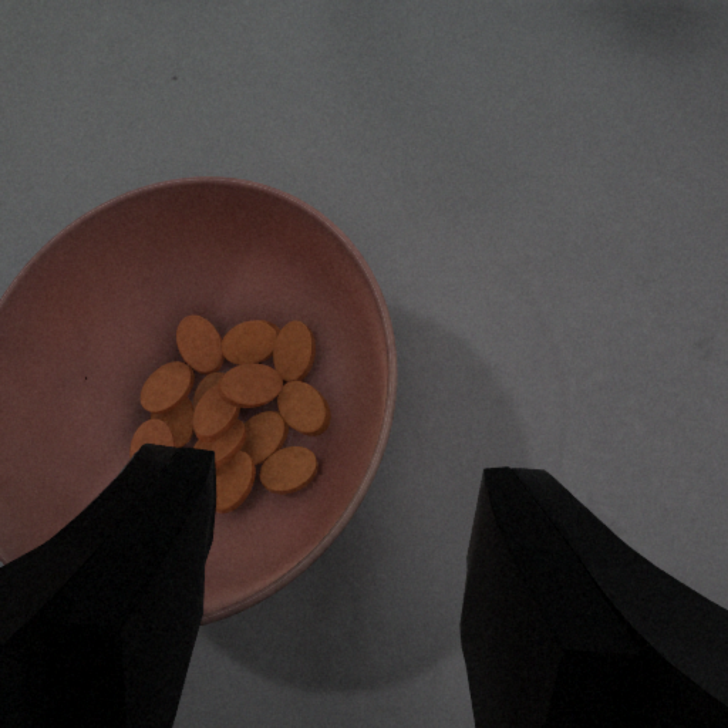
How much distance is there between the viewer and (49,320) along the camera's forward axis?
222 mm

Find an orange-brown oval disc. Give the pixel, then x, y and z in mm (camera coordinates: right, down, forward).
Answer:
(179, 417), at (-66, 19, 240)

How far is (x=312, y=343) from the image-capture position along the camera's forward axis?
231 millimetres

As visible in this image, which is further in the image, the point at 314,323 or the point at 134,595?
the point at 314,323

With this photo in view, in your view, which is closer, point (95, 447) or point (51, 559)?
point (51, 559)

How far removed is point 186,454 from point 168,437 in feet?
0.422

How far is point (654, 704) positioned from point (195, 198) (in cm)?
18.8

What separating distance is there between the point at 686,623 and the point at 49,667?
68mm

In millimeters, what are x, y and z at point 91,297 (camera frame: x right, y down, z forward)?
(-93, -23, 230)

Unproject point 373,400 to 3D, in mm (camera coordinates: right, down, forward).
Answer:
(3, 11, 209)

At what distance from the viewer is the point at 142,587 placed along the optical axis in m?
0.075

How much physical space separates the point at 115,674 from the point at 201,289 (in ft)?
0.605

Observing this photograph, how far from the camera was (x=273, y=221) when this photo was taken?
0.212m

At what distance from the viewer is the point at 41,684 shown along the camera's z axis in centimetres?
6.9

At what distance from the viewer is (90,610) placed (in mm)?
70

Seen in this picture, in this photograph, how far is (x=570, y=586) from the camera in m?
0.081

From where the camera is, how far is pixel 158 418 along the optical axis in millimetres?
240

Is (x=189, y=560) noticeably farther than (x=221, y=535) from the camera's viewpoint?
No
